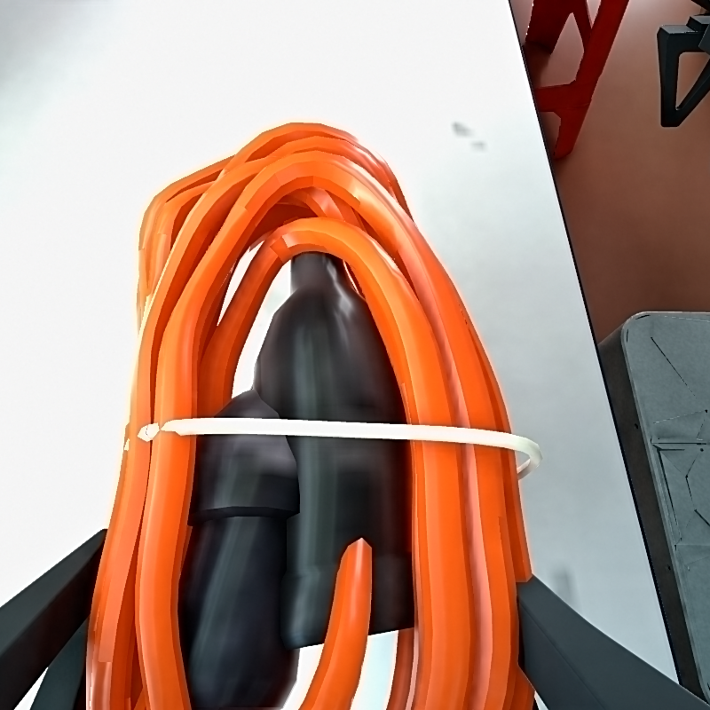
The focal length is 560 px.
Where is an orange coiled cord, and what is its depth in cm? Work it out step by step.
Location: (251, 513)
Endpoints: (126, 413), (510, 426)
Apparent size = √((510 − 126)² + (426 − 413)²) = 384 px
Actual size ≈ 6.3 cm
Depth = focal length × actual size / apparent size = 560 × 6.3 / 384 = 9.2 cm
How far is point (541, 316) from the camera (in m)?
0.21
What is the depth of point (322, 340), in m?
0.09
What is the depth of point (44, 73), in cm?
26.5
